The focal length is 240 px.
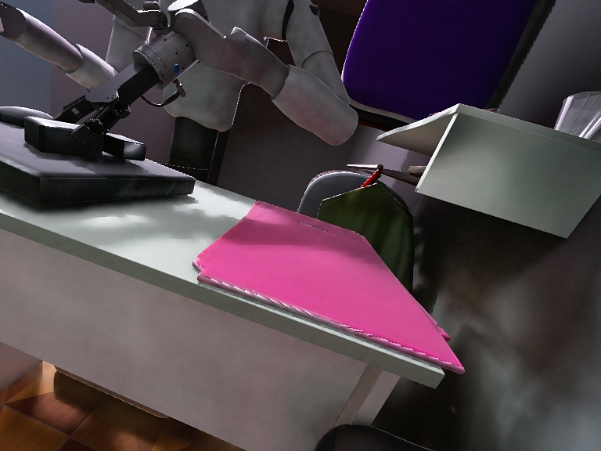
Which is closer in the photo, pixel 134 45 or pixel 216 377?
pixel 216 377

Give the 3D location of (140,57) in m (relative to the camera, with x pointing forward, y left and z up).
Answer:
(0.324, 0.239, 0.247)

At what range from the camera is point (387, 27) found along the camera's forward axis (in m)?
0.81

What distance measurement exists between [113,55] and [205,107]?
0.32 m

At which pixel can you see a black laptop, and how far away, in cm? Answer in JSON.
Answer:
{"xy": [82, 180], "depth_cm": 24.1}

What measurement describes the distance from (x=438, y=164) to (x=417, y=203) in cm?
69.2

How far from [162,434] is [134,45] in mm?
1180

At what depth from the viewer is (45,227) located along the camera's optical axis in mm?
201

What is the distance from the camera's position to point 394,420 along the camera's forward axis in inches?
31.44

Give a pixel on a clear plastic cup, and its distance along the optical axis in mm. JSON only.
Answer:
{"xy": [576, 120], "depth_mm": 487}

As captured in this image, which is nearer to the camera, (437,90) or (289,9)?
(289,9)

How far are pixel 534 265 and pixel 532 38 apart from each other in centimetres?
73.4

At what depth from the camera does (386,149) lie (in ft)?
6.00

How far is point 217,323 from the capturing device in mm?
269

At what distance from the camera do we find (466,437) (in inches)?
22.64

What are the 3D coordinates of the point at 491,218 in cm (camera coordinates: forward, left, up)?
(72.3, -51.7, 2.0)

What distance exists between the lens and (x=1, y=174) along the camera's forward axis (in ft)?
0.69

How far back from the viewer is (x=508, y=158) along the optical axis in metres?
0.49

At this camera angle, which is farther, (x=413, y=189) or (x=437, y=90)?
(x=413, y=189)

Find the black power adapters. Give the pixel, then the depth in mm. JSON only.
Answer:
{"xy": [58, 131], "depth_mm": 261}
